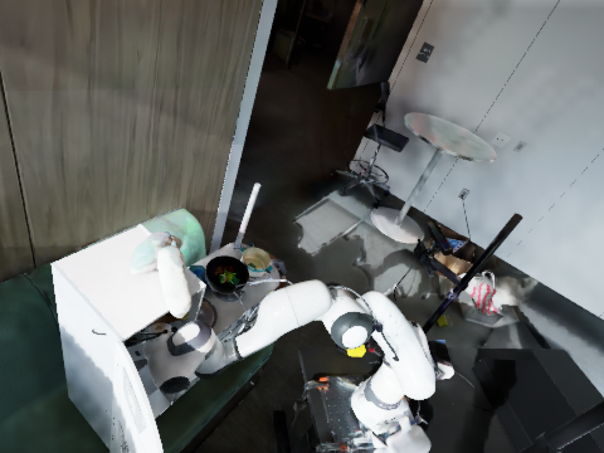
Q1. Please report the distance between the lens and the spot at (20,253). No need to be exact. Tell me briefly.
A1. Its depth is about 4 feet.

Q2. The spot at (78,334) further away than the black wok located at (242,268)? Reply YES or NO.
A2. NO.

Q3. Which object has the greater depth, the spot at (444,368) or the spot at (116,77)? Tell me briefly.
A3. The spot at (444,368) is farther.

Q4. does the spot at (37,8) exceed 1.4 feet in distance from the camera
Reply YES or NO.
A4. YES.

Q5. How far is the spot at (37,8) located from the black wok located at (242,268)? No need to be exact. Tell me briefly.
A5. The distance is about 3 feet.

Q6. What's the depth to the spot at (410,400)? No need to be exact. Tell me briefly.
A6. Close to 5 feet.

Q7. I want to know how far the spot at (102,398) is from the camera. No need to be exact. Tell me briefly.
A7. Maybe 3 feet.

